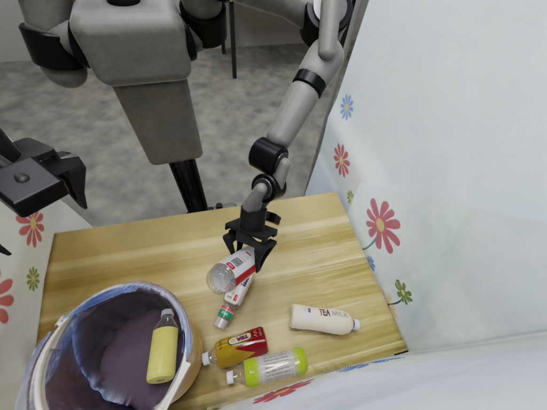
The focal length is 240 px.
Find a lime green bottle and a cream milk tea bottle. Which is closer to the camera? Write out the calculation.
Lime green bottle: at (265, 372), depth ≈ 60.9 cm
Cream milk tea bottle: at (321, 320), depth ≈ 68.9 cm
Comparison: 60.9 < 68.9
Answer: lime green bottle
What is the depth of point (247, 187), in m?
1.925
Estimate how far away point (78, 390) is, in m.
0.469
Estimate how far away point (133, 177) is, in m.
1.877
